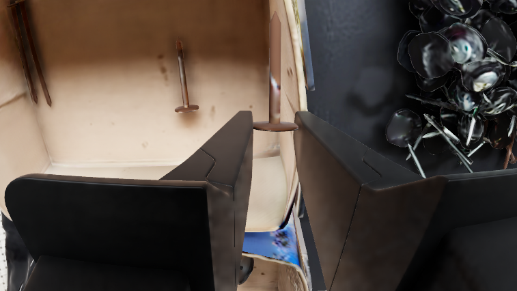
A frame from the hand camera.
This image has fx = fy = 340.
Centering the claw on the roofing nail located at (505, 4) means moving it 5.1 inches to the right and 1.7 inches up.
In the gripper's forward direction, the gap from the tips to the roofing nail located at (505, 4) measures 1.9 inches.
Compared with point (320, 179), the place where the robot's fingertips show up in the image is higher.
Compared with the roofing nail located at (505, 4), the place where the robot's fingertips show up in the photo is lower.
